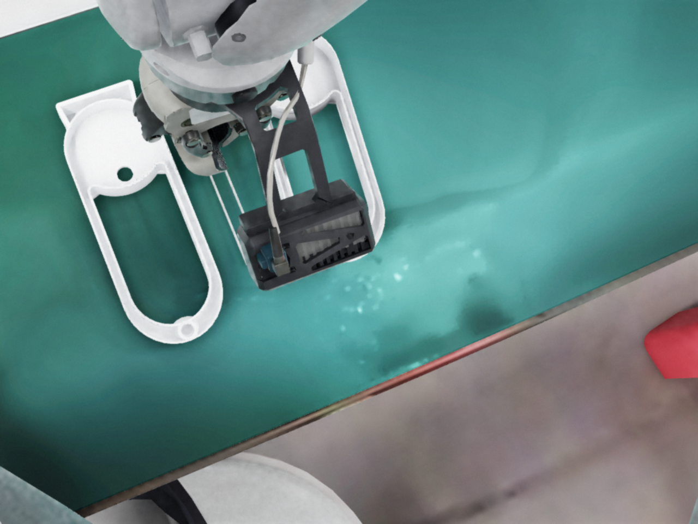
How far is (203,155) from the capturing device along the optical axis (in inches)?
22.56

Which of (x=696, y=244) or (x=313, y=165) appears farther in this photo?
(x=696, y=244)

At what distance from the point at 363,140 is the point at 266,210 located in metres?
0.145

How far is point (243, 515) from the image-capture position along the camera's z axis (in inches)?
37.46

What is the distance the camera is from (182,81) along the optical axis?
0.436 m

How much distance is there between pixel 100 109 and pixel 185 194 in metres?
0.081

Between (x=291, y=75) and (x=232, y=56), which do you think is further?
(x=291, y=75)

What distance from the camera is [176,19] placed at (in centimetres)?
36.2

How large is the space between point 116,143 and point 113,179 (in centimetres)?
2.4

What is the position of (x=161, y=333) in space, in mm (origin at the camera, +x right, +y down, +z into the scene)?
(-116, 44, 600)

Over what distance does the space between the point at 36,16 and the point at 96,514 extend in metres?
0.590

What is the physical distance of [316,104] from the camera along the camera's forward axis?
2.087 ft

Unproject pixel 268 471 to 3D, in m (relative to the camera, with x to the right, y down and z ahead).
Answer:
(-0.082, 0.213, 0.985)

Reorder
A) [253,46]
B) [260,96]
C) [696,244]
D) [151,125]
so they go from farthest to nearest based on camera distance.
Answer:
[696,244] → [151,125] → [260,96] → [253,46]

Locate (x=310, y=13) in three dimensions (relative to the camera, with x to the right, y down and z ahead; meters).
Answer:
(-0.014, -0.090, 0.352)

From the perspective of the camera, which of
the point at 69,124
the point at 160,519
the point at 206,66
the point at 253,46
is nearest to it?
the point at 253,46

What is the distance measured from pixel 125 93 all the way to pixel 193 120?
0.124m

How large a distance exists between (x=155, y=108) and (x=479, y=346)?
26.5 centimetres

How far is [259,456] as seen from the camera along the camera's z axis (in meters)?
1.043

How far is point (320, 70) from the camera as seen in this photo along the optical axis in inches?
25.87

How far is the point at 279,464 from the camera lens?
40.15 inches

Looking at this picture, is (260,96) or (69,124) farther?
(69,124)

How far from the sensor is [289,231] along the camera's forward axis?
0.501 metres
